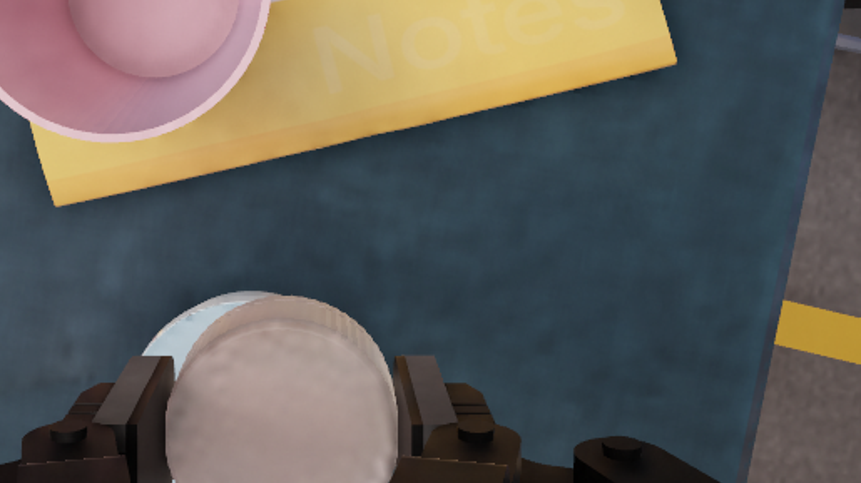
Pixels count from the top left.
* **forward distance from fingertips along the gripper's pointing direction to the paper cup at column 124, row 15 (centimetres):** 17.0
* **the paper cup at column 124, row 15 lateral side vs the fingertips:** left
